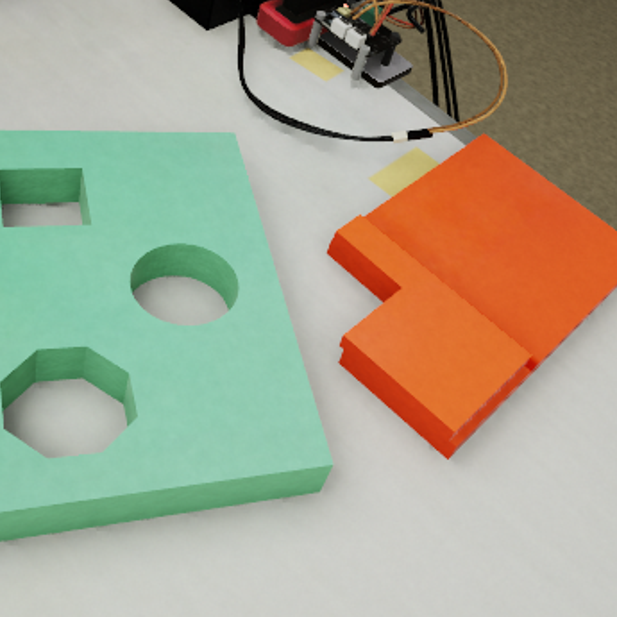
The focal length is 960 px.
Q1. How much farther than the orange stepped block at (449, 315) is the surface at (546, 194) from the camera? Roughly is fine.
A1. It's 8 cm farther away.

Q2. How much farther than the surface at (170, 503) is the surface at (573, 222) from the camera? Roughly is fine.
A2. It's 14 cm farther away.

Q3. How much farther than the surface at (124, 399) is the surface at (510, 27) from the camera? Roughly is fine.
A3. It's 161 cm farther away.

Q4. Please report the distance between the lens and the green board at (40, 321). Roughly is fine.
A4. 36 cm or so.

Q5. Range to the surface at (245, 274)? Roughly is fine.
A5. Depth: 39 cm.

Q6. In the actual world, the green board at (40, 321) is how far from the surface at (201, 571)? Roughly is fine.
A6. My estimate is 11 cm.

